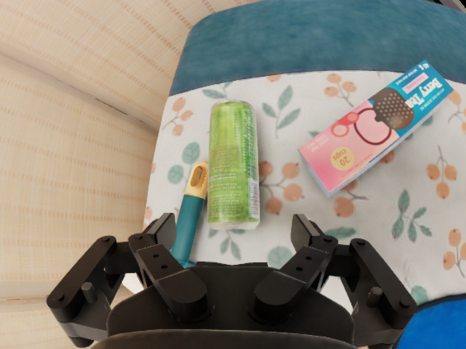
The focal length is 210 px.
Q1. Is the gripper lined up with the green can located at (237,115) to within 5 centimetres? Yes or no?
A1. No

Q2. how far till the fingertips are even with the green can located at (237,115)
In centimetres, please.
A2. 9

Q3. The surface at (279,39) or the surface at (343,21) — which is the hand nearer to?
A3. surface at (279,39)

